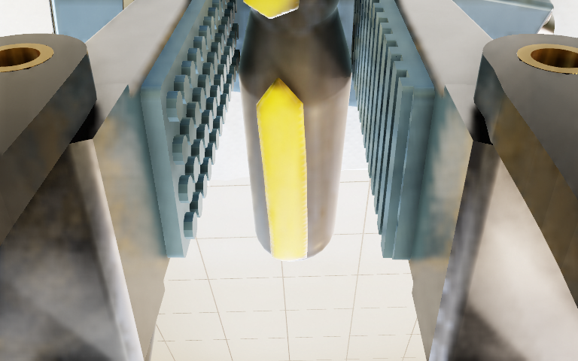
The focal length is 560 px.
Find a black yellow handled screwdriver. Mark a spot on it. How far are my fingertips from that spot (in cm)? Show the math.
Where the fingertips would meet: pixel (295, 17), depth ≈ 10.7 cm
Black yellow handled screwdriver: pixel (296, 78), depth ≈ 10.2 cm
Ahead = object depth - fingertip depth = 10.2 - 10.7 = -0.5 cm
Right of the fingertips ≈ 0.0 cm
Down from the fingertips ≈ 1.3 cm
Distance = √(ahead² + right² + down²) = √((-0.5)² + 0.0² + 1.3²) = 1.4 cm
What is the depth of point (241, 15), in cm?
13.8
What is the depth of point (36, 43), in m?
0.046
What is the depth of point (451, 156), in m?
0.047
